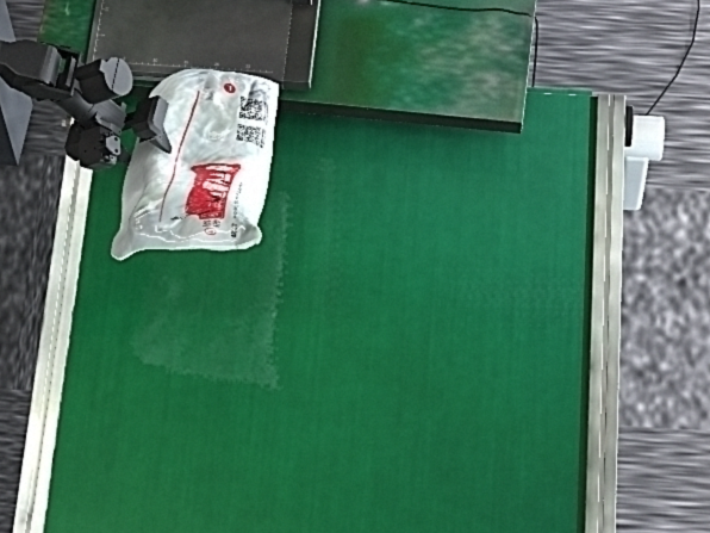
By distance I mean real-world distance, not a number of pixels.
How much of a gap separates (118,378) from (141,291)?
154 millimetres

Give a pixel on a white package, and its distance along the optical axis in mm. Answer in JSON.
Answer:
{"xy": [212, 172], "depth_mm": 3798}

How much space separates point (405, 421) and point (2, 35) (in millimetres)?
1262

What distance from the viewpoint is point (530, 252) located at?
13.043ft

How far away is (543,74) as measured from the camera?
496.6 centimetres

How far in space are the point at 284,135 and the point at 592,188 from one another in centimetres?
50.6

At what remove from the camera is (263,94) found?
12.711ft

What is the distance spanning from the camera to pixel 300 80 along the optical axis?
3985 mm

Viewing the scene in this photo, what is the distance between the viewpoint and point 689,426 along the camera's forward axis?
462.6 centimetres

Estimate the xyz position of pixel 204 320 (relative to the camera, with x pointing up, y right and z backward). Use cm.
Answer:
(-8.4, -23.6, -393.0)

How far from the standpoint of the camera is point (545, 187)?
4029mm

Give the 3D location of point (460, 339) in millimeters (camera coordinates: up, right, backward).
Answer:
(-113, 164, -3907)

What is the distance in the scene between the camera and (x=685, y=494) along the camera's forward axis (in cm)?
456.7

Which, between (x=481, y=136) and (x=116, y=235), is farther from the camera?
(x=481, y=136)

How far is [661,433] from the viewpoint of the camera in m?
4.62

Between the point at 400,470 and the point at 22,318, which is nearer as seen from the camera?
the point at 400,470

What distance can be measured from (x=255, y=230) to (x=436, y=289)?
0.38 meters

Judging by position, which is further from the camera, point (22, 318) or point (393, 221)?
point (22, 318)
